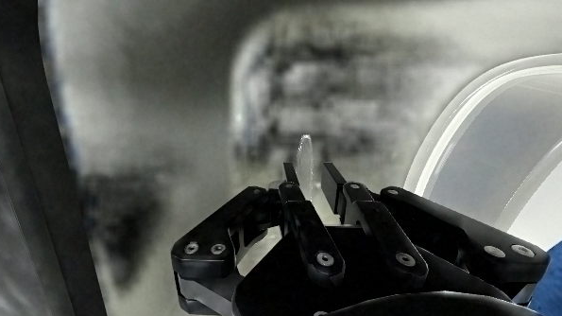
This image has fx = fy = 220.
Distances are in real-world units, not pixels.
The distance of pixel <482, 265> from pixel <278, 131> is about 13 centimetres.
From the viewpoint of this photo, pixel <114, 266> is 7 centimetres away.
From where the picture was taken, pixel <278, 131> is about 18 centimetres away.
Pixel <561, 45> appears at a camera distance of 15 centimetres.
Of pixel <132, 97> and pixel <24, 57>, the camera is closer to pixel <24, 57>.
The distance from the camera to pixel <117, 96> is 6 centimetres.
Between pixel <114, 266> and pixel <132, 97>, the distance is 5 centimetres.
